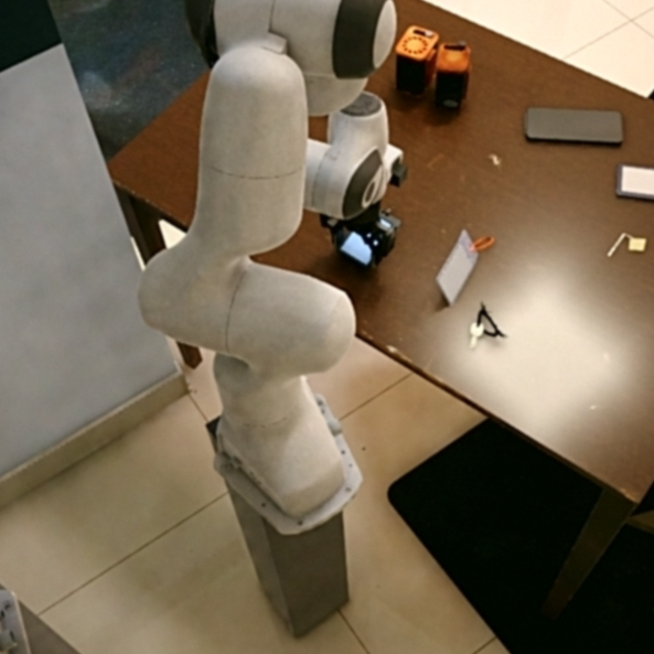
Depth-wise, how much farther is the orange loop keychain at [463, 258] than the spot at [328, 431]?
Estimated 0.29 meters.
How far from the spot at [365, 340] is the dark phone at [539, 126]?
Around 0.55 meters, point to point.
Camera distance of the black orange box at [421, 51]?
1.72 meters, roughly.
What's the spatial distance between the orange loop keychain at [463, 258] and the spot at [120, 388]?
Roughly 0.95 meters.
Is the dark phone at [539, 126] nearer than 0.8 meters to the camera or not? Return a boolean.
false
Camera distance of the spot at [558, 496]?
Depth: 2.14 meters.
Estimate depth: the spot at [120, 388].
2.15 meters from the camera.
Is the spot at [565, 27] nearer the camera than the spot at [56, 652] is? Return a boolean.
false
